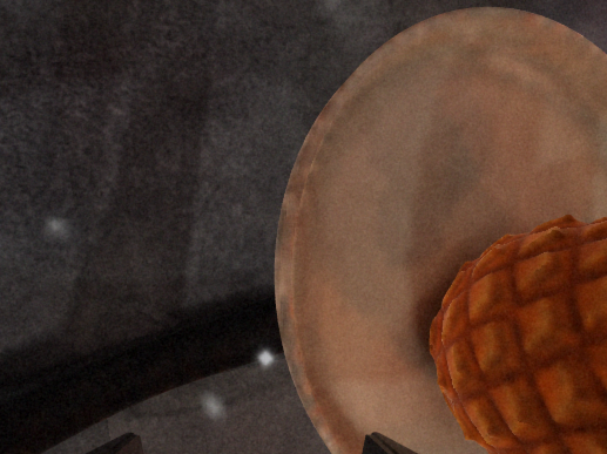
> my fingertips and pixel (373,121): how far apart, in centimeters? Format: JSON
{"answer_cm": 12.3}
